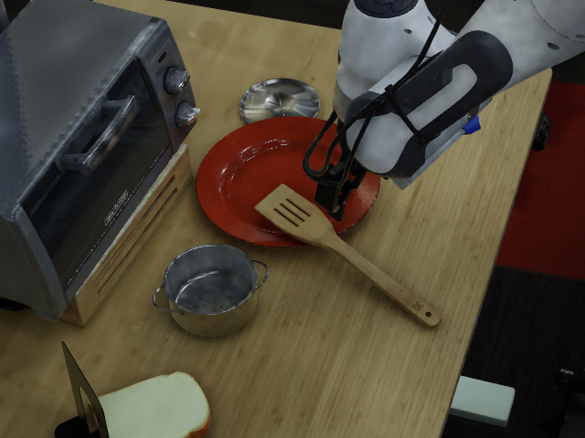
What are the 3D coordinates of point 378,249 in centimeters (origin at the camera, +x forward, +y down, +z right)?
(197.7, 4.1, 11.6)

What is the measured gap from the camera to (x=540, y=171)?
3172 millimetres

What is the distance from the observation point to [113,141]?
1.792 meters

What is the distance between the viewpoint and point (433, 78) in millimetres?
1420

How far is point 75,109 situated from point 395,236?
1.536 ft

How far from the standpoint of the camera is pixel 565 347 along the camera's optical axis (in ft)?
9.310

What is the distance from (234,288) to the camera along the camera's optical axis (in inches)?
76.34

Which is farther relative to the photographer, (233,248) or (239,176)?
(239,176)

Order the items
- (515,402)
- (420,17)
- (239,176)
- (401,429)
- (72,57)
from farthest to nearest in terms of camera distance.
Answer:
(515,402), (239,176), (72,57), (401,429), (420,17)

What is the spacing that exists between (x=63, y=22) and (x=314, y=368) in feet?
1.870

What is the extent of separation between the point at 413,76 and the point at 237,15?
0.927 metres

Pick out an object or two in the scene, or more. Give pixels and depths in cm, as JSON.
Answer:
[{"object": "wooden stand", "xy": [163, 185], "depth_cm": 200.3}, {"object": "wooden spatula", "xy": [307, 219], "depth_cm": 197.2}, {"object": "small silver pot", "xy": [225, 284], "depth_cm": 194.5}, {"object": "grey toaster oven", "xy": [97, 76], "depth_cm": 187.5}, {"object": "black bookend", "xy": [77, 427], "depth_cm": 179.7}]

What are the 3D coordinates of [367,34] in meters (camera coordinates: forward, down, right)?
(1.556, -0.196, 0.080)

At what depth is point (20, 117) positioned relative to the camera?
6.004 ft

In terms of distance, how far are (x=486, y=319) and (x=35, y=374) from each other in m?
1.257

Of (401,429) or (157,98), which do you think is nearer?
(401,429)

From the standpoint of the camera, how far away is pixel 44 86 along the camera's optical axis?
1867 mm

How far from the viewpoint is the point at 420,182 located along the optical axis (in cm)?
206.0
